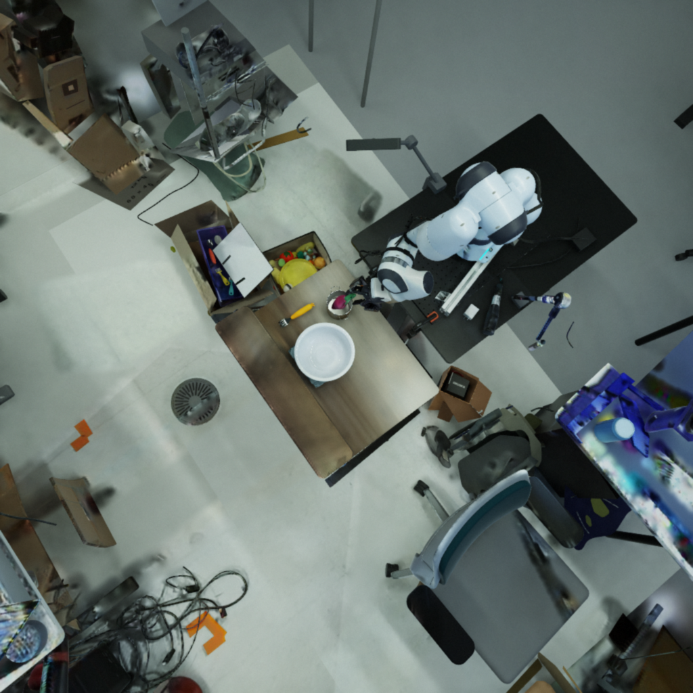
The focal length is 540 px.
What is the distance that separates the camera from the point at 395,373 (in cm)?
197.3

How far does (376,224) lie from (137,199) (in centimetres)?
142.9

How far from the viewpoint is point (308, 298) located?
201.6cm

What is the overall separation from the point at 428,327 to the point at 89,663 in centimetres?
180.4

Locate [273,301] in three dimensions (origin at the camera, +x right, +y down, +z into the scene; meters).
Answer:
(-0.268, -0.166, 2.003)

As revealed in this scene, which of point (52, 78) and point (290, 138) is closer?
point (52, 78)

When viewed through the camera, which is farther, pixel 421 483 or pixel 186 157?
pixel 186 157

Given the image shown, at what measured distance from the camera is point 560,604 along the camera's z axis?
2012mm

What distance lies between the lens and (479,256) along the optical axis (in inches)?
77.54

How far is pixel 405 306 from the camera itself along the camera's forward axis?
2.006 meters

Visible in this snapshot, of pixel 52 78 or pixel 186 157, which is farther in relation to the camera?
pixel 186 157

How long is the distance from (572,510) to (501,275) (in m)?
1.160

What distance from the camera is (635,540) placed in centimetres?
232.5

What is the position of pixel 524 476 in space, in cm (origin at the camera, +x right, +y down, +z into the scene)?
(54.1, 39.3, 164.9)

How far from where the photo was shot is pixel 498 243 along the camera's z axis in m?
1.393

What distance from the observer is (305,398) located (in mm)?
1795

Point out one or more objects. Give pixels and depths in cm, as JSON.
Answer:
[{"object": "blue cylinder", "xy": [617, 427], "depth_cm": 178.3}, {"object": "black tapered cylinder", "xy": [495, 314], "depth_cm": 197.9}, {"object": "white bowl", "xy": [313, 348], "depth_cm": 194.7}]

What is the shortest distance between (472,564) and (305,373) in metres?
0.957
